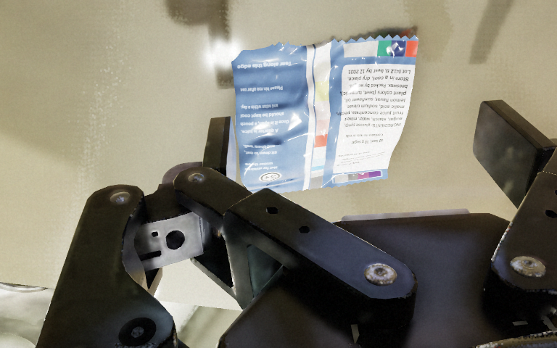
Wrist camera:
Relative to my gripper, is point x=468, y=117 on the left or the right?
Right

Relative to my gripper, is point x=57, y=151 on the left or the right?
Left

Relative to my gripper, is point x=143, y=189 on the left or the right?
Left

